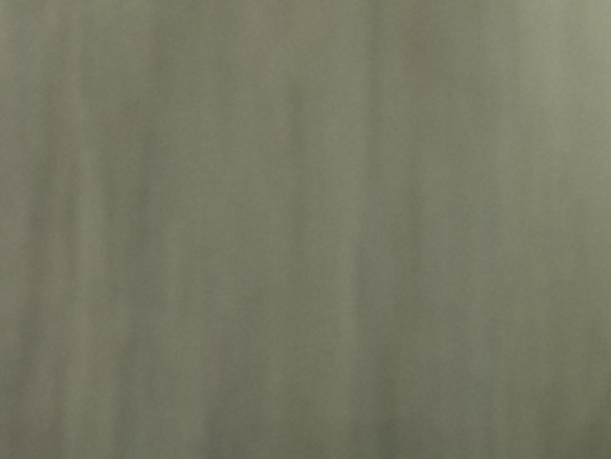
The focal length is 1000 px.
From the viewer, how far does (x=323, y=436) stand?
0.04 m

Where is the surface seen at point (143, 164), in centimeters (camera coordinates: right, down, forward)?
(-0.7, -0.3, 4.3)

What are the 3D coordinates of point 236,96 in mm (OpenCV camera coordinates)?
(-3, -6, 43)

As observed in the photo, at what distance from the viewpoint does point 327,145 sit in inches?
1.65

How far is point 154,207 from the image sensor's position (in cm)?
4.3

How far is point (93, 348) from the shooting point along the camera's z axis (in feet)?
0.14

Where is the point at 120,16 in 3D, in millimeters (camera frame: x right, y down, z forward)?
(-8, -10, 46)

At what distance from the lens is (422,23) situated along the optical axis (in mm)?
44

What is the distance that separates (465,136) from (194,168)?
0.45 inches

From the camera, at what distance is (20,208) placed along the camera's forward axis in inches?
1.82

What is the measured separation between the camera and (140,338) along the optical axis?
4.1cm

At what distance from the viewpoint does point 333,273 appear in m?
0.04

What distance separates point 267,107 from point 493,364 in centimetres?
1.4

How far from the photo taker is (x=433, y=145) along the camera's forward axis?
42 millimetres
